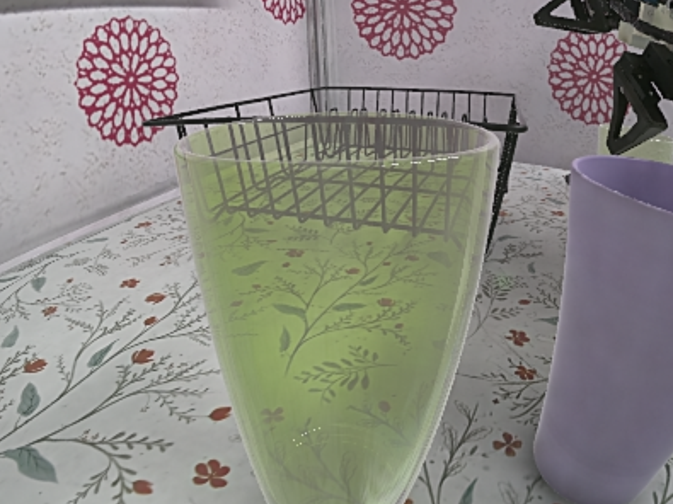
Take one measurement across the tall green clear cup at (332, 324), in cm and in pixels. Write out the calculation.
Physical size ~ 6.7 cm
Edge pixels: (213, 345), (475, 301)
Size in the image = sqrt((475 - 213)**2 + (345 - 301)**2) = 266 px
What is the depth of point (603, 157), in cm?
14.4
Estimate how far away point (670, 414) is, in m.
0.102
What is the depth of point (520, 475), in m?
0.162
